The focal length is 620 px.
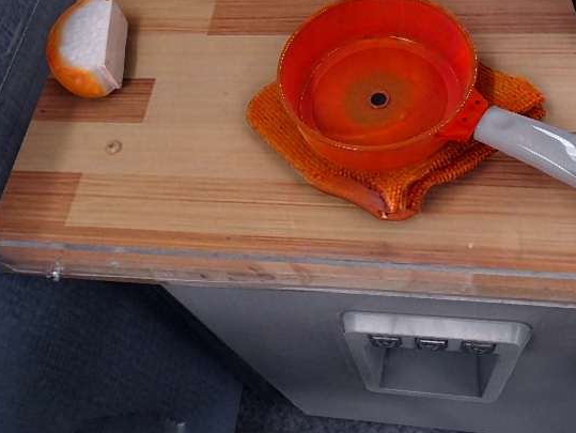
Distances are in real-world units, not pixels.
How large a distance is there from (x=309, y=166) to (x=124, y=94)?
12.0 cm

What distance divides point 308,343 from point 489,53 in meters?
0.256

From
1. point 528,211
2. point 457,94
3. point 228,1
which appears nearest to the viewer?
point 528,211

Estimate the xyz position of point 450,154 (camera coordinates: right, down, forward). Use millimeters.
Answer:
(74, -28, 278)

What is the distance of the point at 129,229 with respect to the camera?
1.008 feet

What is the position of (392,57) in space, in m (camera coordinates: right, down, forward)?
(0.053, -0.080, 0.310)

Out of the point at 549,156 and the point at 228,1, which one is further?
the point at 228,1

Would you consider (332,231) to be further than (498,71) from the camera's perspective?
No

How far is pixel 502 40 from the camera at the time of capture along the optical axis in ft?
1.032

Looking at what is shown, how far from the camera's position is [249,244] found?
0.290 meters

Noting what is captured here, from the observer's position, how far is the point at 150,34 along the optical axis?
0.365m

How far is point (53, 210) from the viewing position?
32.1 centimetres

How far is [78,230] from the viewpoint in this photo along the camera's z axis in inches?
12.32

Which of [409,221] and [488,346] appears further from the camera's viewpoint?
[488,346]

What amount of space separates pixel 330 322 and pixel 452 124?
7.62 inches

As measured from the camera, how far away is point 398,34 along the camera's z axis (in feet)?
1.030

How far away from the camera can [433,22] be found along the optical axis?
0.295 m

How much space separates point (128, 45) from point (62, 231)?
0.118m

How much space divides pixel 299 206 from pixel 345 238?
0.093 feet

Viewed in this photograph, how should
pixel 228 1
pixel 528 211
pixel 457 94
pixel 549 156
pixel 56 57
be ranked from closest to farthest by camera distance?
1. pixel 549 156
2. pixel 528 211
3. pixel 457 94
4. pixel 56 57
5. pixel 228 1

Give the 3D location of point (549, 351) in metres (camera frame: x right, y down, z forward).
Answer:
(0.173, 0.089, 0.401)

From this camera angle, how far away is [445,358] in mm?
535

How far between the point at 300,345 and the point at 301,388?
0.594 ft
